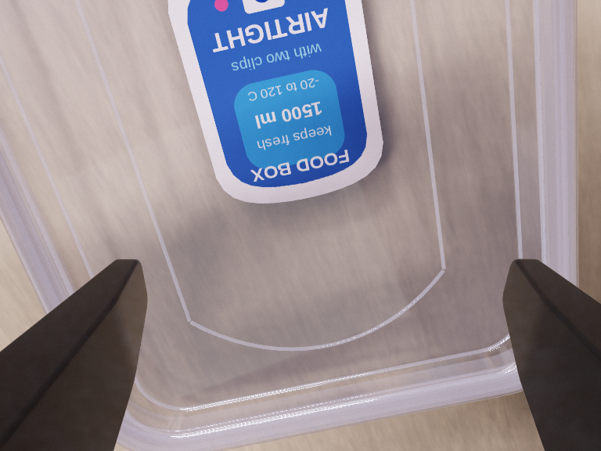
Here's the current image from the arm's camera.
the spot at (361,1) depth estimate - 127 mm
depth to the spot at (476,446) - 200 mm
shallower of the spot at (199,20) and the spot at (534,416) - the spot at (534,416)
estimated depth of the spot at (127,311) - 96 mm
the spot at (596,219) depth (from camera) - 165 mm
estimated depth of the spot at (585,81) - 148 mm
